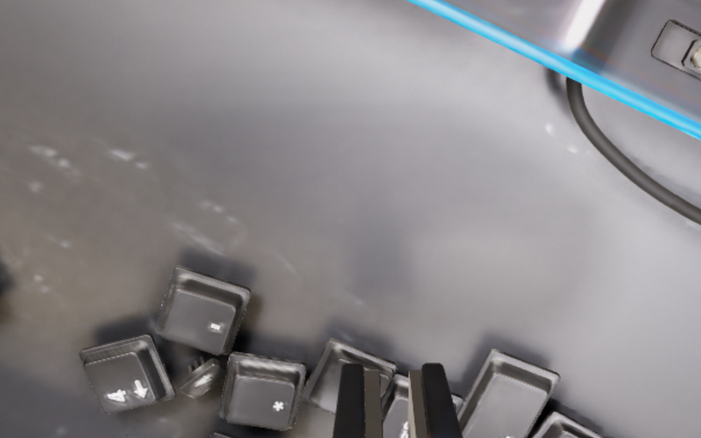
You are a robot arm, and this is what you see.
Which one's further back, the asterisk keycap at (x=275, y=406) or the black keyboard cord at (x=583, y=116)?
The asterisk keycap, it's more distant.
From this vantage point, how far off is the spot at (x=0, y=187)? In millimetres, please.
Somewhere near 221 mm.
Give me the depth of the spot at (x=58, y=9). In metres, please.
Somewhere near 0.207 m.
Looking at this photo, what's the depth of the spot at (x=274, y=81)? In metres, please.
The spot at (x=274, y=81) sits about 0.212 m away.
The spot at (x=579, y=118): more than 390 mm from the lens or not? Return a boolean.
false
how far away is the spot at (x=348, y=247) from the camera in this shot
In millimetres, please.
Somewhere near 226 mm.
